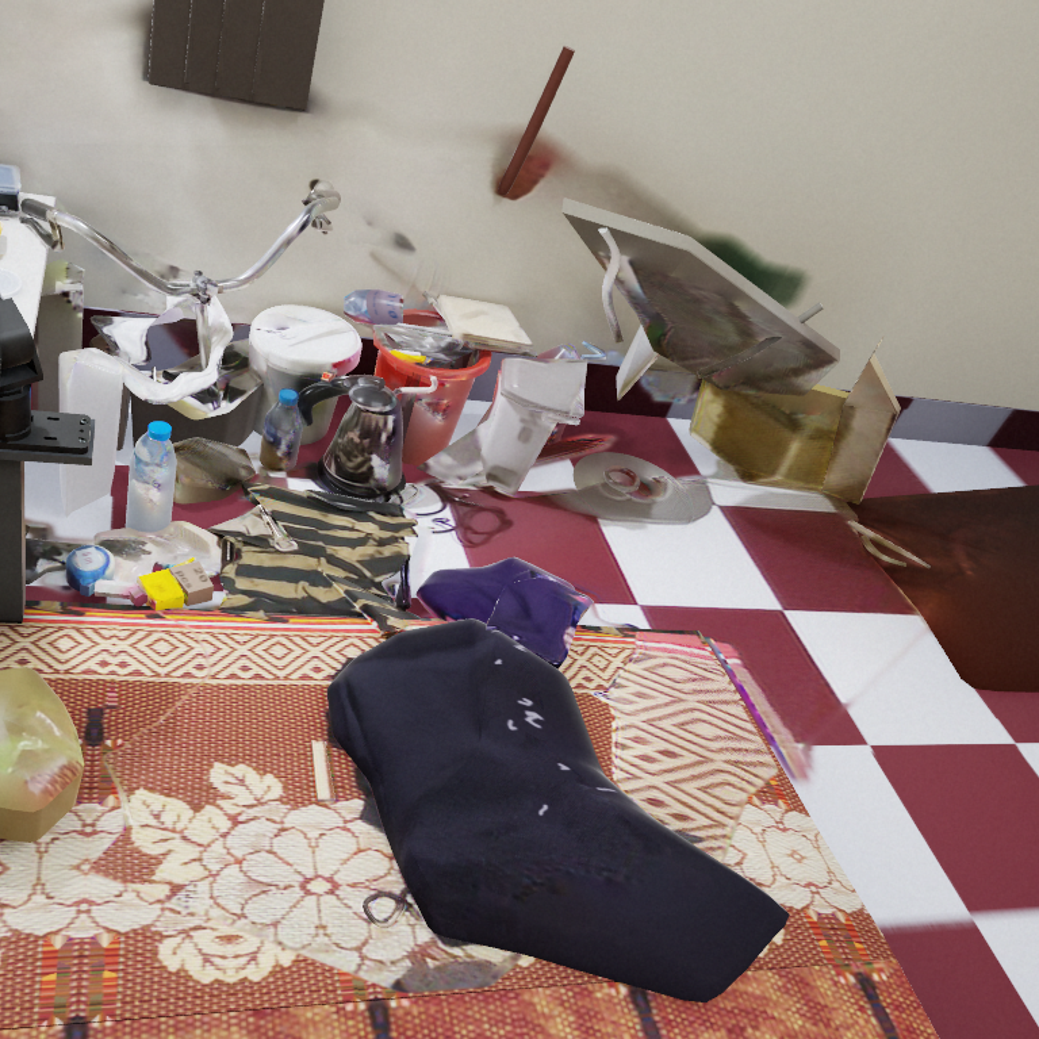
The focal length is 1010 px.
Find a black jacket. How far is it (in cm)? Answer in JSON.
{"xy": [490, 727], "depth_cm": 137.7}
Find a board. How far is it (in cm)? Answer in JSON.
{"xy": [678, 307], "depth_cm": 181.6}
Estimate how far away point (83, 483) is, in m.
1.65
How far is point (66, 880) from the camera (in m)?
1.16
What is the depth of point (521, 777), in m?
1.34
